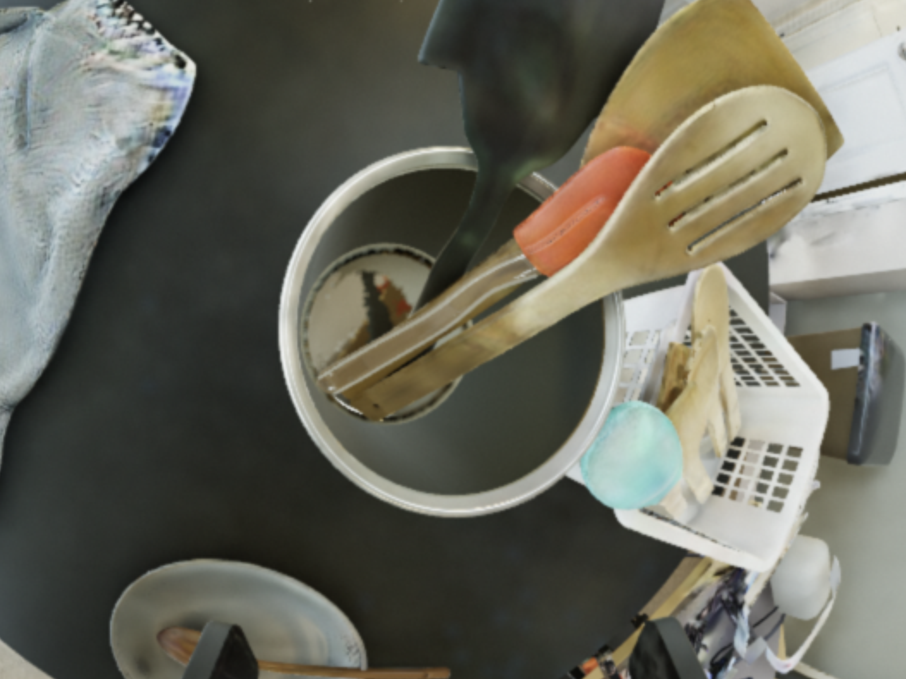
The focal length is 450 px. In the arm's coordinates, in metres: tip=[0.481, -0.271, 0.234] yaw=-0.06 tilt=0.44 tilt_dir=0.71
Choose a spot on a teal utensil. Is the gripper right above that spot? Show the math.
Teal utensil: pixel (647, 468)
Going straight down, the gripper lands at: (334, 428)
Error right in the picture ≈ 0.143 m
Error up in the picture ≈ -0.005 m
Picture right, in the arm's axes = (cos(yaw), sin(yaw)) = (cos(-0.06), sin(-0.06)) = (0.998, -0.060)
Picture up, in the arm's axes = (-sin(yaw), cos(yaw)) = (0.060, 0.998)
Move = error right × picture right + error up × picture up = 0.143 × (0.998, -0.060) + (-0.005) × (0.060, 0.998) = (0.142, -0.014) m
Target = tip + move = (0.481, -0.271) + (0.142, -0.014) = (0.623, -0.285) m
Distance to move = √(0.142² + (-0.014)²) = 0.143 m
Lined up (within 0.02 m)? 0.143 ≥ 0.02, so no
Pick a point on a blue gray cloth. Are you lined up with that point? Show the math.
Blue gray cloth: pixel (74, 133)
Going straight down, the gripper lands at: (334, 428)
Error right in the picture ≈ -0.208 m
Error up in the picture ≈ 0.206 m
Picture right, in the arm's axes = (cos(yaw), sin(yaw)) = (cos(-0.06), sin(-0.06)) = (0.998, -0.060)
Picture up, in the arm's axes = (-sin(yaw), cos(yaw)) = (0.060, 0.998)
Move = error right × picture right + error up × picture up = -0.208 × (0.998, -0.060) + 0.206 × (0.060, 0.998) = (-0.195, 0.218) m
Target = tip + move = (0.481, -0.271) + (-0.195, 0.218) = (0.286, -0.053) m
Distance to move = √((-0.195)² + 0.218²) = 0.292 m
Lined up (within 0.02 m)? 0.292 ≥ 0.02, so no
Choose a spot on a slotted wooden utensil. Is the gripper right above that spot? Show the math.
Slotted wooden utensil: pixel (655, 243)
Going straight down, the gripper lands at: (334, 428)
Error right in the picture ≈ 0.102 m
Error up in the picture ≈ 0.101 m
Picture right, in the arm's axes = (cos(yaw), sin(yaw)) = (cos(-0.06), sin(-0.06)) = (0.998, -0.060)
Picture up, in the arm's axes = (-sin(yaw), cos(yaw)) = (0.060, 0.998)
Move = error right × picture right + error up × picture up = 0.102 × (0.998, -0.060) + 0.101 × (0.060, 0.998) = (0.108, 0.095) m
Target = tip + move = (0.481, -0.271) + (0.108, 0.095) = (0.589, -0.176) m
Distance to move = √(0.108² + 0.095²) = 0.144 m
Lined up (within 0.02 m)? 0.144 ≥ 0.02, so no
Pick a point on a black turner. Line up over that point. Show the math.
Black turner: pixel (523, 31)
Going straight down, the gripper lands at: (334, 428)
Error right in the picture ≈ 0.041 m
Error up in the picture ≈ 0.174 m
Picture right, in the arm's axes = (cos(yaw), sin(yaw)) = (cos(-0.06), sin(-0.06)) = (0.998, -0.060)
Picture up, in the arm's axes = (-sin(yaw), cos(yaw)) = (0.060, 0.998)
Move = error right × picture right + error up × picture up = 0.041 × (0.998, -0.060) + 0.174 × (0.060, 0.998) = (0.051, 0.171) m
Target = tip + move = (0.481, -0.271) + (0.051, 0.171) = (0.532, -0.100) m
Distance to move = √(0.051² + 0.171²) = 0.178 m
Lined up to begin with (within 0.02 m)? 0.178 ≥ 0.02, so no
